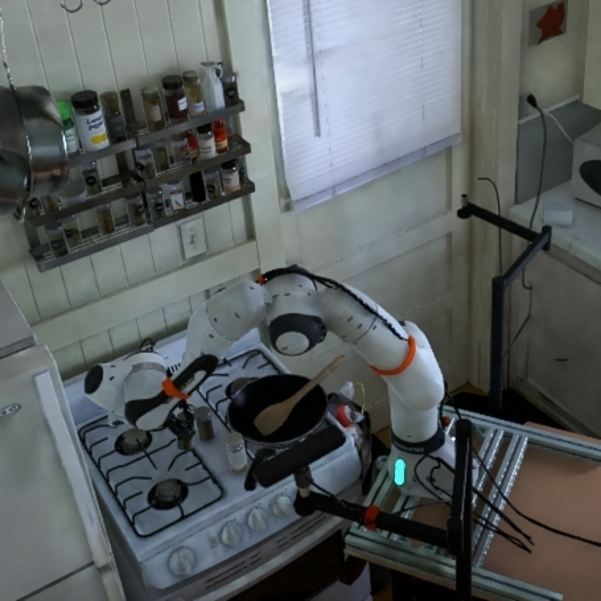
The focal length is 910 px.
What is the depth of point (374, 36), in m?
2.80
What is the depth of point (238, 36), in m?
2.40
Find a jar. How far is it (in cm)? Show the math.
Pixel: (193, 90)
Edges: (189, 70), (197, 117)
Span in pixels = √((197 − 189)² + (117 − 70)²) = 48 px
Actual span ≈ 12.3 cm
Depth = focal length × actual span / span in pixels = 910 × 12.3 / 48 = 233.2 cm
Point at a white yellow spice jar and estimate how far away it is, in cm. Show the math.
Pixel: (99, 140)
Edges: (82, 91), (97, 150)
Span in pixels = √((97 − 82)² + (150 − 91)²) = 61 px
Actual span ≈ 14.6 cm
Depth = focal length × actual span / span in pixels = 910 × 14.6 / 61 = 217.8 cm
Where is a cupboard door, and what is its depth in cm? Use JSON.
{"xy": [573, 313], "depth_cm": 327.6}
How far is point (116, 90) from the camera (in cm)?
229.1
